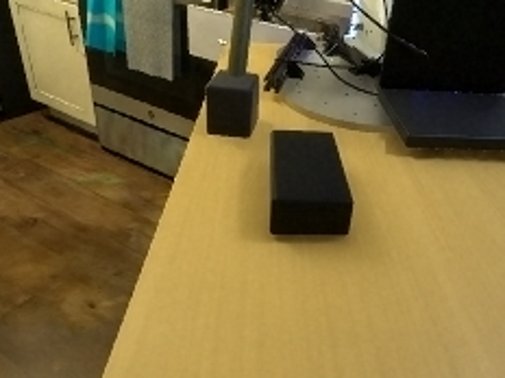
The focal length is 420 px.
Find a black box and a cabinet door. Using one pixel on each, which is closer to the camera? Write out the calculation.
Black box: pixel (312, 185), depth ≈ 38.9 cm
Cabinet door: pixel (66, 61), depth ≈ 196.0 cm
Compare the depths: 38.9 < 196.0
Closer: black box
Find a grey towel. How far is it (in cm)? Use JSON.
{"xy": [162, 42], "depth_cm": 150.9}
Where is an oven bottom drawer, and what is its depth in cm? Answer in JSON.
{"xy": [155, 148], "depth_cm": 186.3}
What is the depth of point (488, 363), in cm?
28.8
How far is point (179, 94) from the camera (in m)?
1.664
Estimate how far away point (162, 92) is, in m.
1.707
